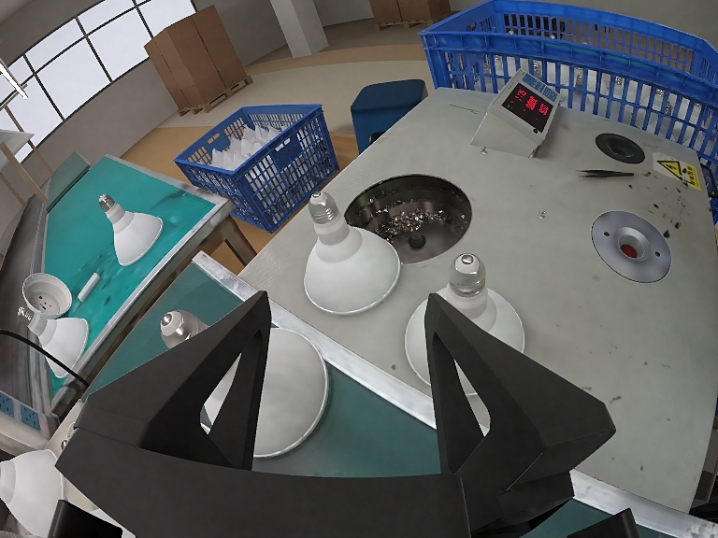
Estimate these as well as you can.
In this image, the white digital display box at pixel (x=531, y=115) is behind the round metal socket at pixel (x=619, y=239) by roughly eleven centimetres.
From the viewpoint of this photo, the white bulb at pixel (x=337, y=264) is thirty-four centimetres away.
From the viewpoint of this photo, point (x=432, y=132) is fifty-six centimetres away.
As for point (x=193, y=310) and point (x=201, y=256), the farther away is point (x=201, y=256).
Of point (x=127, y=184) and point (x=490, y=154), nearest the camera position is point (x=490, y=154).
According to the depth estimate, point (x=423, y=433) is twenty-one centimetres from the camera.
